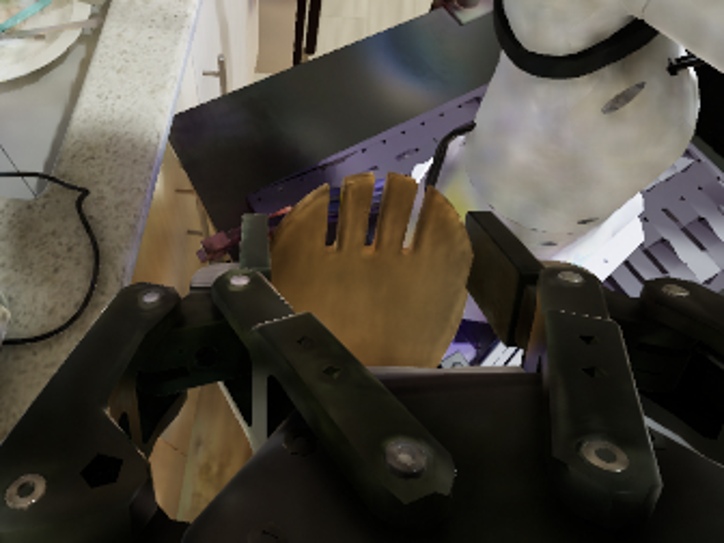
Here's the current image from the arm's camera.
The depth of point x=539, y=46 is 11 in.
The depth of point x=203, y=54 is 31 in.
The depth of point x=395, y=82 is 26 in.
The depth of point x=597, y=449 is 3 in.
